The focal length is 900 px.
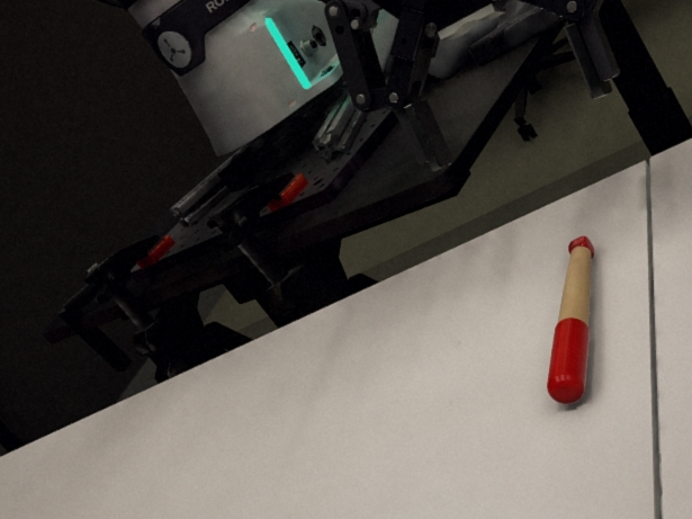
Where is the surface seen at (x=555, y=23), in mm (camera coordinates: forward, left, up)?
(777, -182, 205)

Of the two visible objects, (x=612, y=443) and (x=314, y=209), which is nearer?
(x=612, y=443)

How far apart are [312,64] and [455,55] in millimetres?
146

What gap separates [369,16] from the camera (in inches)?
18.60

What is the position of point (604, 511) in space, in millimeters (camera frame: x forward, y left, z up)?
(331, -96, -94)

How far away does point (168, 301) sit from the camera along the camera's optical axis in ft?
3.045

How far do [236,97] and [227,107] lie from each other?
14mm

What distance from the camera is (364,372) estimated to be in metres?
0.549

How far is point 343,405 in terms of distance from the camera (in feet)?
1.734

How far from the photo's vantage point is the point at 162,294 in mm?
873

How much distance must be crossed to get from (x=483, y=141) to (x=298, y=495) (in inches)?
12.56

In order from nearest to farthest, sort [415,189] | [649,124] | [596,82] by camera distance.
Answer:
[596,82]
[415,189]
[649,124]

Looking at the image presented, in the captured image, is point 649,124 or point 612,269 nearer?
point 612,269

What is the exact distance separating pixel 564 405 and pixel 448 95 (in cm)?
46.2

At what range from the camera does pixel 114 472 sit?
664mm

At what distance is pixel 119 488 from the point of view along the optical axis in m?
0.633

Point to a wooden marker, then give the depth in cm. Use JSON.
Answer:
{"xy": [577, 291], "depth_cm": 44.5}

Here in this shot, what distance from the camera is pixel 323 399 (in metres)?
0.552
